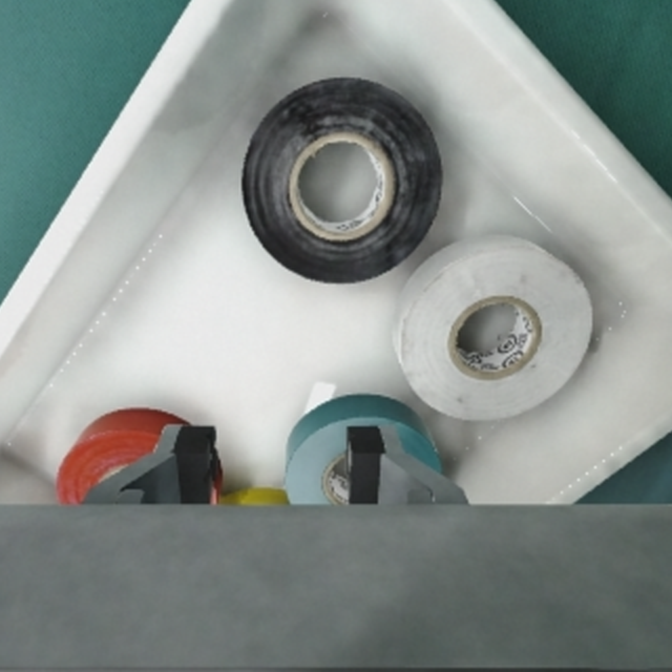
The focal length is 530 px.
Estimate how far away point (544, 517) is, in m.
0.107
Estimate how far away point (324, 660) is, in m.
0.079
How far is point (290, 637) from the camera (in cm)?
8.3
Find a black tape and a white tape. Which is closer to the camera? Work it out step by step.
Black tape: pixel (414, 175), depth ≈ 18.6 cm
White tape: pixel (549, 360), depth ≈ 21.7 cm
Depths: 18.6 < 21.7
Closer to the camera: black tape
